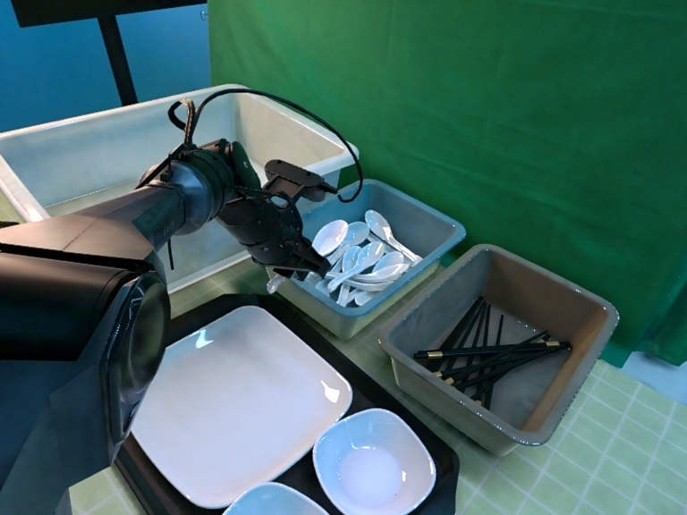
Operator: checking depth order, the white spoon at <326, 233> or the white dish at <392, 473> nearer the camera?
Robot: white dish
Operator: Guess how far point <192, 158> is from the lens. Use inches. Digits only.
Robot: 15
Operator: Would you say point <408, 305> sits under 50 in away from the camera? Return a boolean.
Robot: True
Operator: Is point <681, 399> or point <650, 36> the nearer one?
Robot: point <650, 36>
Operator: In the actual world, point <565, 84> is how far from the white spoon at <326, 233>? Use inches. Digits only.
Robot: 15
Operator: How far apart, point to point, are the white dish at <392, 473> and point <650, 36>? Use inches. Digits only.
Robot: 23
